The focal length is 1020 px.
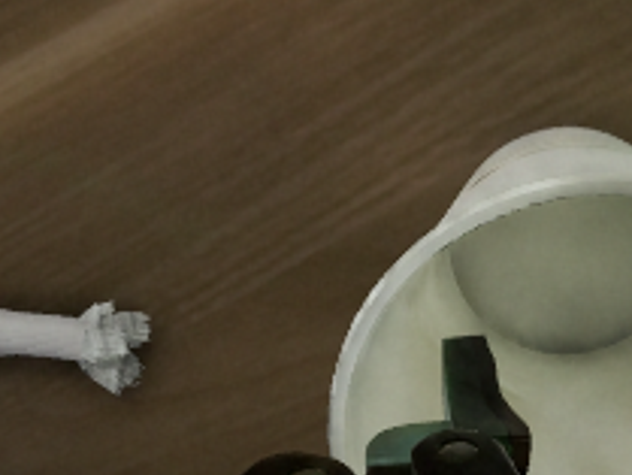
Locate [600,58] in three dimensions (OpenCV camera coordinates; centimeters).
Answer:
(7.2, -4.5, 25.5)

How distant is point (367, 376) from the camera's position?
181mm

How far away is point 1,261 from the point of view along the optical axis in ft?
0.922

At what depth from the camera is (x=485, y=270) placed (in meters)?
0.266

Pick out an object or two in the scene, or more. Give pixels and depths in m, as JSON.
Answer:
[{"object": "thick white rope", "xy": [110, 361], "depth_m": 0.278}]

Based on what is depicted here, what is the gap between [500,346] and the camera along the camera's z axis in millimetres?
266

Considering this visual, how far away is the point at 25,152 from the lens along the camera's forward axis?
0.273 metres

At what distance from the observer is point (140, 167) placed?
271 millimetres

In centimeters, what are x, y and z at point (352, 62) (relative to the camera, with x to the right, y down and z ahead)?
(0.9, -4.5, 26.0)

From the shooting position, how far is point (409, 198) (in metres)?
0.268

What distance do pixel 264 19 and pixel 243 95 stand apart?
0.020 metres

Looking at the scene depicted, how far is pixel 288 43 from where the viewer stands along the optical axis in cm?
26.0
